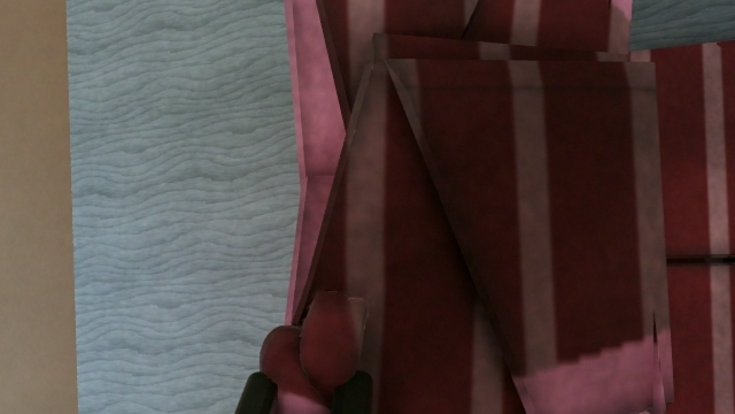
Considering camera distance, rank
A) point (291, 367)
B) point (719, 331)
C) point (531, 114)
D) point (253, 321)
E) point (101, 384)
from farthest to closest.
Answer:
point (101, 384) → point (253, 321) → point (719, 331) → point (531, 114) → point (291, 367)

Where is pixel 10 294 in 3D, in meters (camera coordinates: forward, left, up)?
(0.566, 0.230, -0.057)

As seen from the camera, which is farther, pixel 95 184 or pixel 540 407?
pixel 95 184

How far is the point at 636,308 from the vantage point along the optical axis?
0.577 ft

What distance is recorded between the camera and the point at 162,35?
44.9cm

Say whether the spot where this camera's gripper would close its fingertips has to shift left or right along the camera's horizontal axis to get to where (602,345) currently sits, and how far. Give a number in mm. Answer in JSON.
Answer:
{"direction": "right", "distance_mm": 57}

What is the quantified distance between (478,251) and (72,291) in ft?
1.414

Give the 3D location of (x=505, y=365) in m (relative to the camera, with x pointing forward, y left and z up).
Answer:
(0.174, -0.027, -0.031)

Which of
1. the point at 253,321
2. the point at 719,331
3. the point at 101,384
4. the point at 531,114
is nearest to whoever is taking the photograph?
the point at 531,114

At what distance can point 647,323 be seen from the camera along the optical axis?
17.6 cm

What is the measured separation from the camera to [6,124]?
586 millimetres

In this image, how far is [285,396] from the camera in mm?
151

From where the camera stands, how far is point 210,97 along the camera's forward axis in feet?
1.418

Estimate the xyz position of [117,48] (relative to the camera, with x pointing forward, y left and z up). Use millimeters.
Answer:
(460, 131, 83)

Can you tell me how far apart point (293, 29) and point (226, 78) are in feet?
0.770

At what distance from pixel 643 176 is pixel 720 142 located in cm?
16.7

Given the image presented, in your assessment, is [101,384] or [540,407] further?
[101,384]

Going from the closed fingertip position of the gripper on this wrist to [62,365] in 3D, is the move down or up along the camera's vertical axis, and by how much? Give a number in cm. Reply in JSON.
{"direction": "down", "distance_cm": 5.8}

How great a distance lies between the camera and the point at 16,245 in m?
0.569

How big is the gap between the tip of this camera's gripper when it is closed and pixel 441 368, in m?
0.028

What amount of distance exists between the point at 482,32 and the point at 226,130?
254mm

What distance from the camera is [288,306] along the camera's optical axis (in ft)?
0.626

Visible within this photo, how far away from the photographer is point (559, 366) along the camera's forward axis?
171 millimetres

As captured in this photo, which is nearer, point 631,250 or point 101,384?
point 631,250

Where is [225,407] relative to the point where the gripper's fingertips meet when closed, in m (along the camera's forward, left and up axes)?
(0.244, 0.055, -0.053)

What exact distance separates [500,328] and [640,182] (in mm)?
42

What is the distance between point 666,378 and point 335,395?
0.238ft
